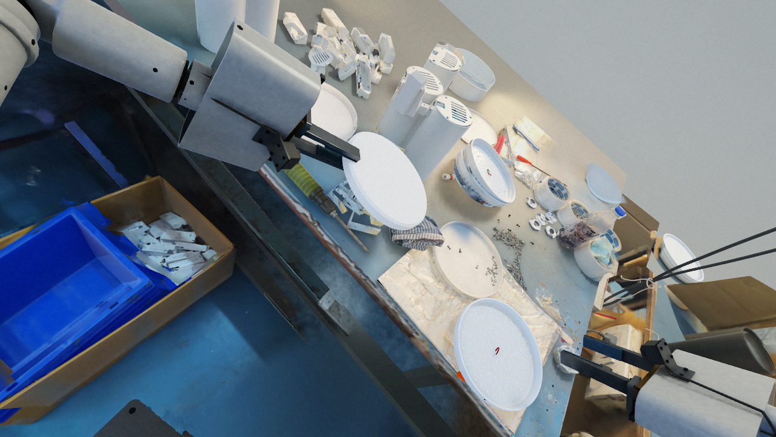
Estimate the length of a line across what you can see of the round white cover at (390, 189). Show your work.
Actual size: about 16.3 cm
Endpoints: (352, 136), (416, 225)
Apparent size = sqrt((416 - 352)^2 + (225 - 136)^2) = 110 px
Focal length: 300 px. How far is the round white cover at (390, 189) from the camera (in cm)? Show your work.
Depth = focal length * actual size / apparent size = 300 * 16.3 / 110 = 44.5 cm
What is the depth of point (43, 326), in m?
0.84
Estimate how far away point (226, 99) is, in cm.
29.0
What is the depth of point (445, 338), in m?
0.51
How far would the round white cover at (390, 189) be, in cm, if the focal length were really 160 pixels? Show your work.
Depth = focal length * actual size / apparent size = 160 * 16.3 / 110 = 23.7 cm
